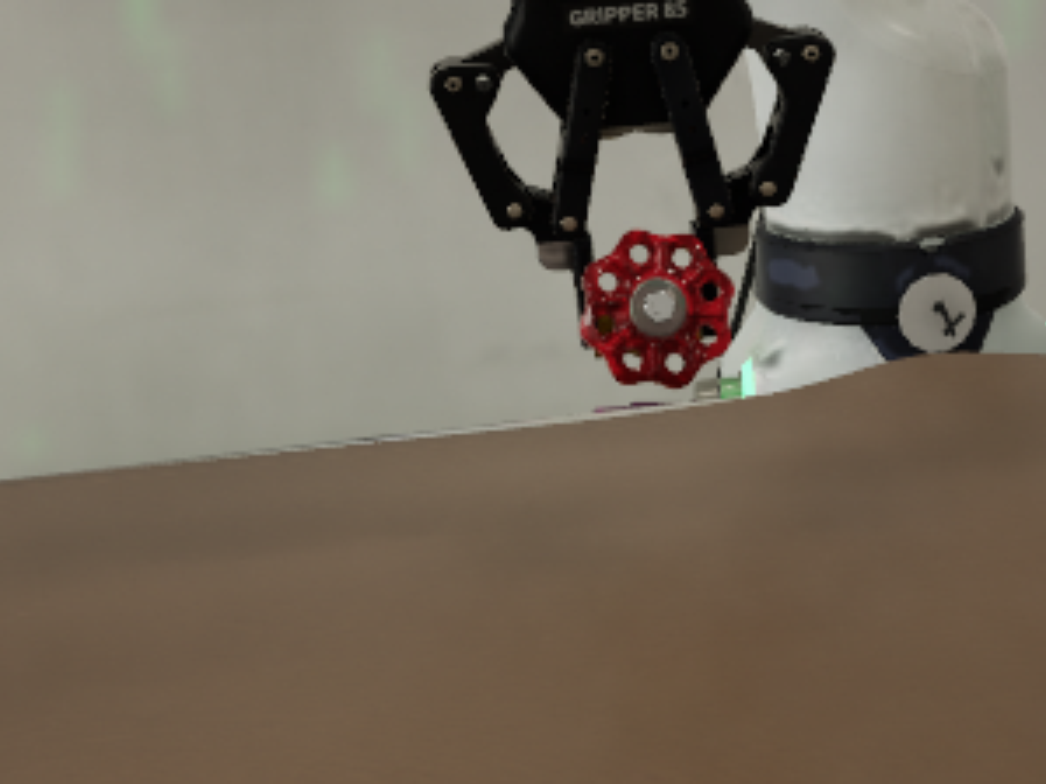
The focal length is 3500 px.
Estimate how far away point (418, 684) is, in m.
1.081
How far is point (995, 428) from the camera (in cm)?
133.1
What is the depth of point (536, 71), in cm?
117.6
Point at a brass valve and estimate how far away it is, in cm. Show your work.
Position in the image: (659, 323)
Edge pixels: (650, 381), (661, 234)
Apparent size = sqrt((661 - 650)^2 + (381 - 234)^2) = 147 px
Actual size ≈ 4.8 cm
Depth = focal length * actual size / apparent size = 3500 * 4.8 / 147 = 114.3 cm
